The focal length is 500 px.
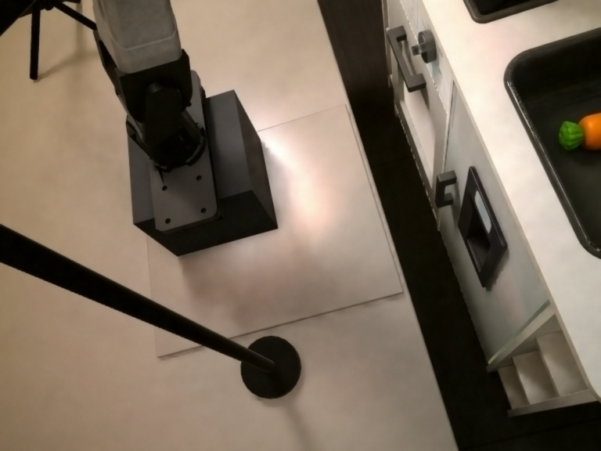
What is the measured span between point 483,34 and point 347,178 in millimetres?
229

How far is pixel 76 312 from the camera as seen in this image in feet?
2.204

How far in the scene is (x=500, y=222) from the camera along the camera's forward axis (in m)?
0.561

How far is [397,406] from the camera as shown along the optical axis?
54.4 cm

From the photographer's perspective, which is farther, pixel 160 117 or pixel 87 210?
pixel 87 210

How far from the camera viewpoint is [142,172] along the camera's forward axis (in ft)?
1.915

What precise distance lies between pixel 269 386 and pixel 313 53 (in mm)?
480

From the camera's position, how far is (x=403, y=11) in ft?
2.498

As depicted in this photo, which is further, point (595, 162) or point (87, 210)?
point (87, 210)

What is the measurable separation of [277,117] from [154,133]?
0.279 meters

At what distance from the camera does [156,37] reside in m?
0.410

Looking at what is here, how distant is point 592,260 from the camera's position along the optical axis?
1.445 ft

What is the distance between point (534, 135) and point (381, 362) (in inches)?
11.35

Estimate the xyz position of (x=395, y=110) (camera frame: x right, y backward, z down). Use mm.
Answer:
(219, -1157, -266)

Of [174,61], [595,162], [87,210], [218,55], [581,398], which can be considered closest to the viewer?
[174,61]

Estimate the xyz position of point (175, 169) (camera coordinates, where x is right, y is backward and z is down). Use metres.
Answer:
(-0.137, -0.550, -0.061)

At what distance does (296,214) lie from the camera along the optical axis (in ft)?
2.134

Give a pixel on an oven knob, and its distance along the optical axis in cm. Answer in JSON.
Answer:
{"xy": [426, 43], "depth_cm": 62.4}
